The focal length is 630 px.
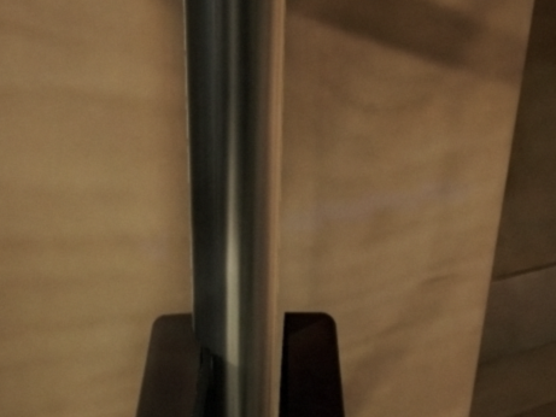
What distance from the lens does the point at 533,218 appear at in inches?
25.80

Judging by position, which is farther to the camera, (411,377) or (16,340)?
(411,377)

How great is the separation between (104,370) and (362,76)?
66 mm

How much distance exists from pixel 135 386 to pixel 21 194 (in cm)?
4.0

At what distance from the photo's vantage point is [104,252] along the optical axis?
0.097 metres

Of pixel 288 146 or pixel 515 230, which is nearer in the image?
pixel 288 146

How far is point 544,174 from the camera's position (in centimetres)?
64.1

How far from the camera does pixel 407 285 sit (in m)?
0.130

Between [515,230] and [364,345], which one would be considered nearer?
[364,345]

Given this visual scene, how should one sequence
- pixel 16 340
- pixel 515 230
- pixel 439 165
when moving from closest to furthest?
pixel 16 340 → pixel 439 165 → pixel 515 230

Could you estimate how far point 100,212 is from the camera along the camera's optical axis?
0.310ft

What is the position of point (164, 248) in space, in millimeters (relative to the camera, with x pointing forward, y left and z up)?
(101, 18, -7)

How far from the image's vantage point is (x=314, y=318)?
8.2cm

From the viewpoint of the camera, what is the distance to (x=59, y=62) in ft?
0.278

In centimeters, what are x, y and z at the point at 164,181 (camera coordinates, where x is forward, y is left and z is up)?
(9.8, 1.8, 0.4)

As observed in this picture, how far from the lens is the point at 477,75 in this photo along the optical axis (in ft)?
0.393

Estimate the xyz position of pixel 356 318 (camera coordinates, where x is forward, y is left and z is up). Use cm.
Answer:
(12.6, -1.6, -2.2)

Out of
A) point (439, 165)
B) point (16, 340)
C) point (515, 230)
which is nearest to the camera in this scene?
point (16, 340)

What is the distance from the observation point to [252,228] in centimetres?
7.1

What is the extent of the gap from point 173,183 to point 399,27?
47 millimetres

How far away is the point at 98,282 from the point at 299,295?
0.125 feet
